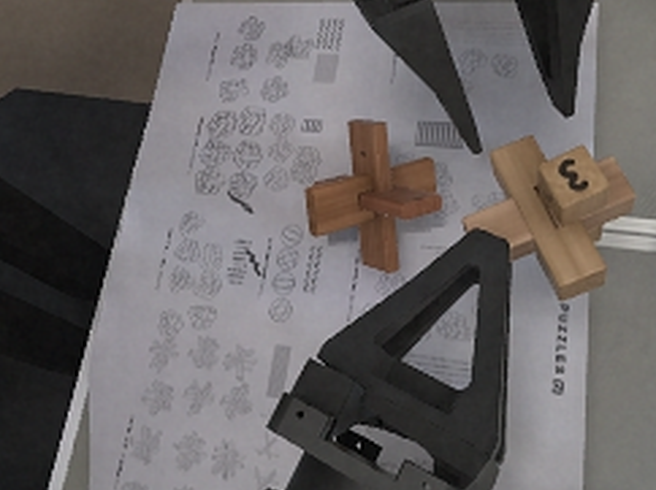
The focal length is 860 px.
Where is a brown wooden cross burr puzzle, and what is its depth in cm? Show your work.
Pixel: (391, 198)
Edges: (363, 194), (438, 209)
Apparent size = √((438 - 363)² + (209 - 194)²) = 76 px
Physical size ≈ 4.3 cm
Depth = focal length × physical size / apparent size = 860 × 4.3 / 76 = 48.7 cm
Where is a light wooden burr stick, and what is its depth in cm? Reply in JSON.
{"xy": [570, 171], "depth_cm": 30.8}
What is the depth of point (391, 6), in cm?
27.2
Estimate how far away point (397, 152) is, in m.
0.548
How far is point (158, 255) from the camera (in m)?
0.563
